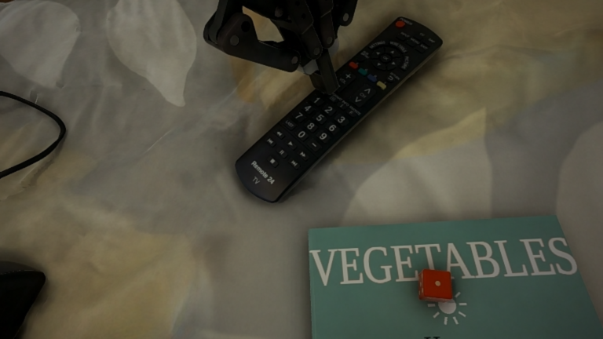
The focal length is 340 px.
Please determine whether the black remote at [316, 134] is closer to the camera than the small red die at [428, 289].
no

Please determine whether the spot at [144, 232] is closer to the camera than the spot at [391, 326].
no

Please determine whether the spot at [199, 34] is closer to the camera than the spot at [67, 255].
no

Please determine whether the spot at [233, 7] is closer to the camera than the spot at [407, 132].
yes

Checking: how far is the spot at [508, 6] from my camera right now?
31.2 cm

